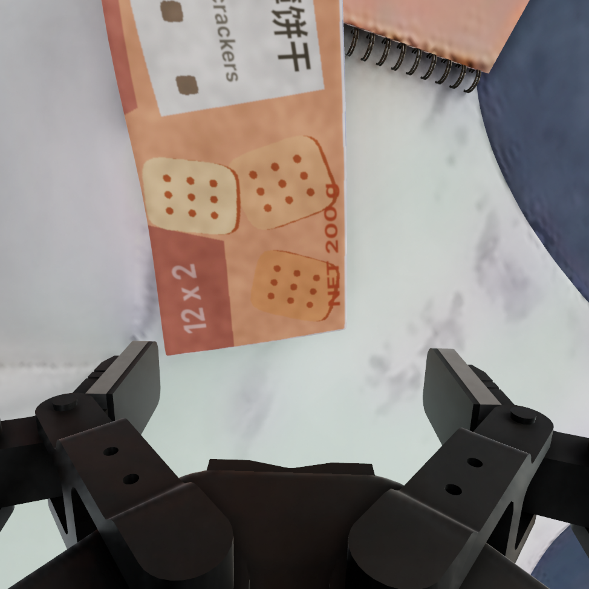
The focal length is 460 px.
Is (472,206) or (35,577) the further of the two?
(472,206)

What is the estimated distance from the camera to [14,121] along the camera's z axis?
0.689ft

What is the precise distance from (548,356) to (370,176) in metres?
0.162

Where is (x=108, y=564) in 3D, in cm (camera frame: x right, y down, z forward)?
(-2.6, 3.7, 6.3)

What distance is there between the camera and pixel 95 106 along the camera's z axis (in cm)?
21.4

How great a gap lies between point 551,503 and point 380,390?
17.8 cm

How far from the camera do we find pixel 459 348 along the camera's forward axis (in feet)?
0.914

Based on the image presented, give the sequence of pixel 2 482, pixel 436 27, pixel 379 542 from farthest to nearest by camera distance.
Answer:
1. pixel 436 27
2. pixel 2 482
3. pixel 379 542

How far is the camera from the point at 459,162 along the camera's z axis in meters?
0.252

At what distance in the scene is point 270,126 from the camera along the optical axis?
0.582 feet

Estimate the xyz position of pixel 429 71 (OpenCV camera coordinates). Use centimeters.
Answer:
(6.7, -11.2, 23.1)

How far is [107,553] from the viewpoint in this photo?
0.065m

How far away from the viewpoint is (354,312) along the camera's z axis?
0.858 ft

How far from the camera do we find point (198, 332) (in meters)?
0.200

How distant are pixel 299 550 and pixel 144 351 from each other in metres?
0.082

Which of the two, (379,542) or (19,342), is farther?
(19,342)

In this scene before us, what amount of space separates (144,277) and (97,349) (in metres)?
0.046

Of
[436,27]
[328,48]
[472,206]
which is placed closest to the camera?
[328,48]

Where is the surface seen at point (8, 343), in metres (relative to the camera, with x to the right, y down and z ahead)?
(-0.147, 0.025, 0.232)

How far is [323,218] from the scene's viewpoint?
0.191 metres

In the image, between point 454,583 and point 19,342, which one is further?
point 19,342

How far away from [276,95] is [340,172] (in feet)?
0.127

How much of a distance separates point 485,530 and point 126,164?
215 millimetres
